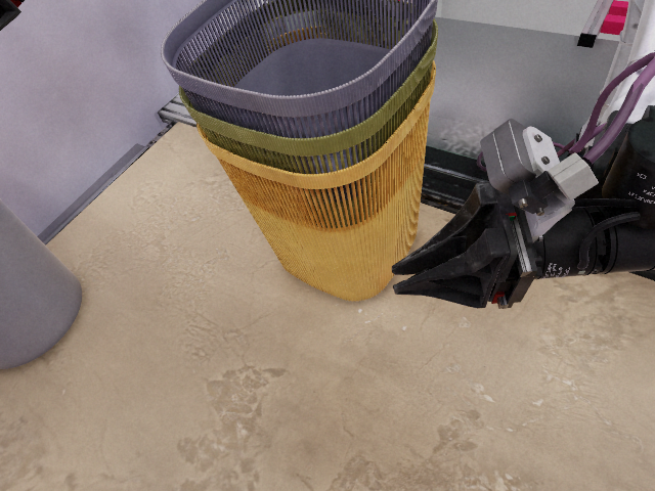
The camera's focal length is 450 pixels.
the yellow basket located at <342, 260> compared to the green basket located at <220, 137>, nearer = The green basket
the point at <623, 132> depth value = 36.7 cm
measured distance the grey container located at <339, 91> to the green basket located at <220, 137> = 16.3 cm
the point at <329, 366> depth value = 63.0 cm
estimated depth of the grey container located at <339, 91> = 35.7 cm
